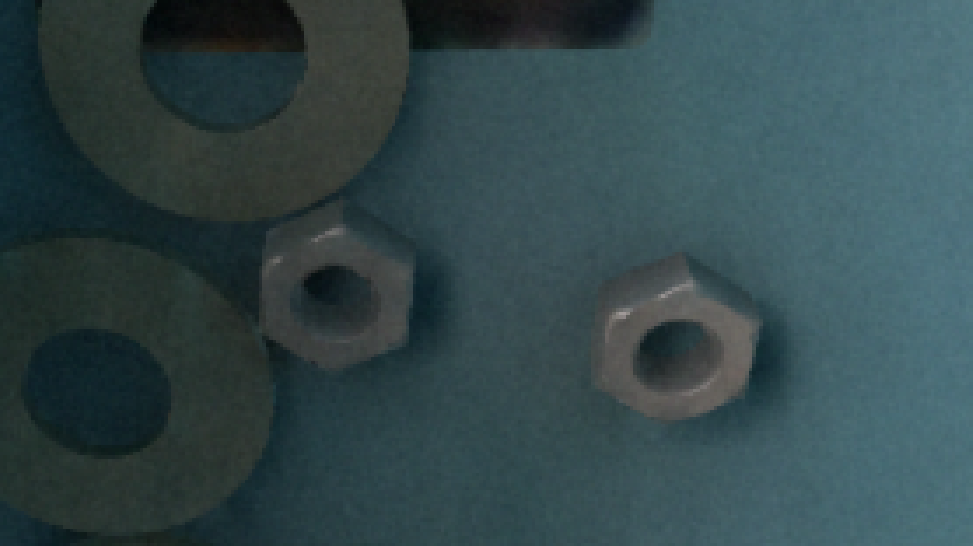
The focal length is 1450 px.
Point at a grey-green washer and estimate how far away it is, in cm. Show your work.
Position in the image: (110, 57)
Opposite edges: (39, 40), (409, 40)
Apparent size = 409 - 39 = 370 px
Physical size: about 2.3 cm
Distance = focal length * physical size / apparent size = 1450 * 2.3 / 370 = 9.0 cm
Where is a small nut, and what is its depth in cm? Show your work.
Position in the image: (652, 292)
Opposite edges: (591, 372), (755, 306)
Apparent size = sqrt((755 - 591)^2 + (372 - 306)^2) = 177 px
Physical size: about 1.1 cm
Distance = focal length * physical size / apparent size = 1450 * 1.1 / 177 = 9.0 cm
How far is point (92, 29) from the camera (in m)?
0.09
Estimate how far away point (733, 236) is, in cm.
9.7
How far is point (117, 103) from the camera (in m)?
0.09
